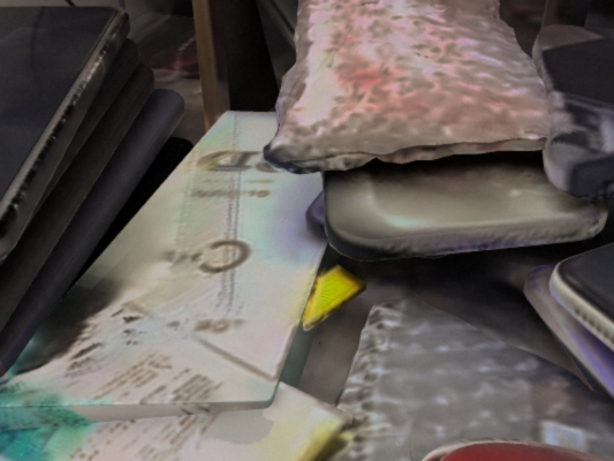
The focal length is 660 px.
So how far is the point at [104, 408] from the pink bubble wrap bag @ [372, 57]?
a) 11.9 centimeters
b) 6.5 centimeters
=> a)
Along the viewing direction, how far away is the point at [104, 408]?
a) 15.4 centimeters
b) 7.5 centimeters
c) 3.7 centimeters
=> a)
Work out how far the pink bubble wrap bag @ [372, 57] is from the camera's viewpoint.
a) 19.1 centimeters
b) 10.0 centimeters
c) 36.7 centimeters
d) 5.2 centimeters
=> a)
How much farther than the point at [244, 254] is the point at [523, 38] from the camera?
a) 10.9 centimeters
b) 6.8 centimeters
c) 17.7 centimeters
=> c)
How far off is the point at [35, 395] from whoever took this picture?
a) 8.9 centimeters
b) 15.5 centimeters
=> b)
